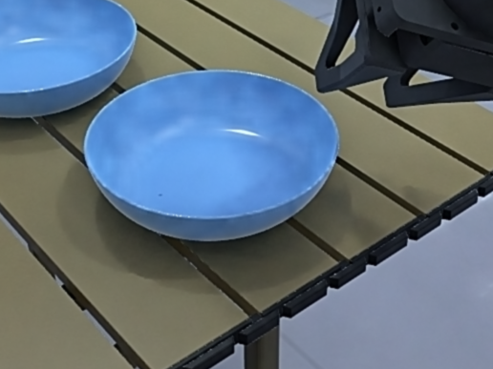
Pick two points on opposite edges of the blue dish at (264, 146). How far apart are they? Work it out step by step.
Real size ≈ 13.3 cm
Edge pixels: (84, 155), (337, 155)
Apparent size = 337 - 84 = 253 px
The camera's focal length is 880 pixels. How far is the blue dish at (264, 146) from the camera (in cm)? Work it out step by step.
Distance from the camera = focal length × real size / apparent size = 880 × 13.3 / 253 = 46.3 cm
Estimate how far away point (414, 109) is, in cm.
54.8
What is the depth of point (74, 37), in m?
0.610
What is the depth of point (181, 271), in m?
0.423
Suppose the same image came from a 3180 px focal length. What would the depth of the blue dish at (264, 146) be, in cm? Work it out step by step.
Distance from the camera = focal length × real size / apparent size = 3180 × 13.3 / 253 = 167.2 cm
